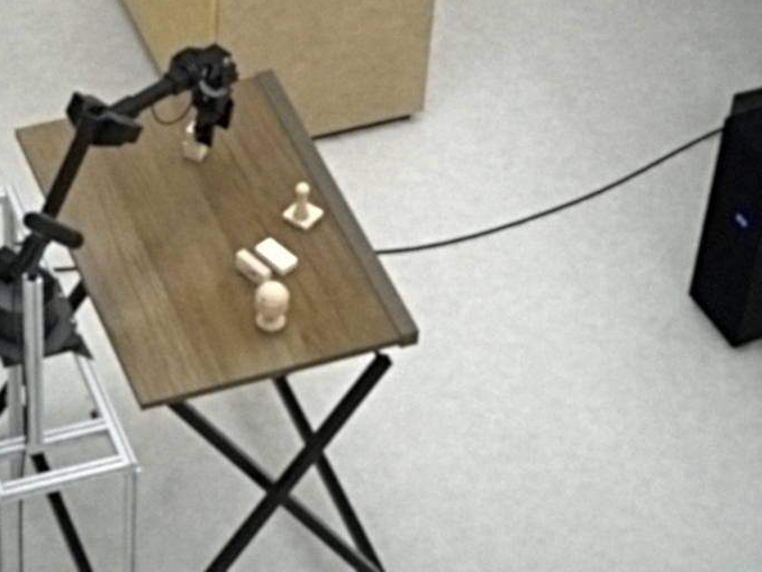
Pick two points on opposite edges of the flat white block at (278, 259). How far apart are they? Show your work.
Actual span ≈ 6.3 cm
Edge pixels: (260, 245), (292, 269)
Apparent span = sqrt((292 - 260)^2 + (269 - 245)^2) = 40 px
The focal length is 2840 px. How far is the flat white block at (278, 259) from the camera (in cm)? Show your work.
Depth = focal length * actual span / apparent span = 2840 * 6.3 / 40 = 447.3 cm
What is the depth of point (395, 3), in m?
5.413
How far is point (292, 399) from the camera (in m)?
4.965
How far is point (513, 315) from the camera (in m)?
5.286
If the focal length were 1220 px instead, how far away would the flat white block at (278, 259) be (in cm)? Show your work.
Depth = focal length * actual span / apparent span = 1220 * 6.3 / 40 = 192.2 cm
